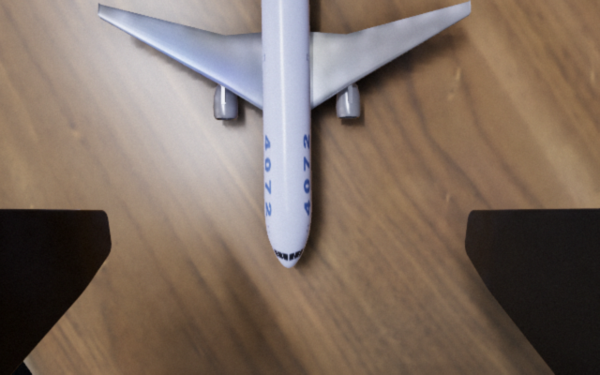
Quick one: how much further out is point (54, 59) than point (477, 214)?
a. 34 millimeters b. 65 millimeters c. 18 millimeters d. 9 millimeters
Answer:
b
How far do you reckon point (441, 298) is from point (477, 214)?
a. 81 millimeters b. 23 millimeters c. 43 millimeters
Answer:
a
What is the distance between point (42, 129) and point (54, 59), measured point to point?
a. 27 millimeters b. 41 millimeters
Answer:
a
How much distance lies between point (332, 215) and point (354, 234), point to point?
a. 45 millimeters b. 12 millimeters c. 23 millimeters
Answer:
b
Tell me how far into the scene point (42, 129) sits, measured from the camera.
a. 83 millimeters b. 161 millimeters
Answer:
b
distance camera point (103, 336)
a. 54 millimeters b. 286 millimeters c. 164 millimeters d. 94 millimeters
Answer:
c
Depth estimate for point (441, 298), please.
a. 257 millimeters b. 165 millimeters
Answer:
b
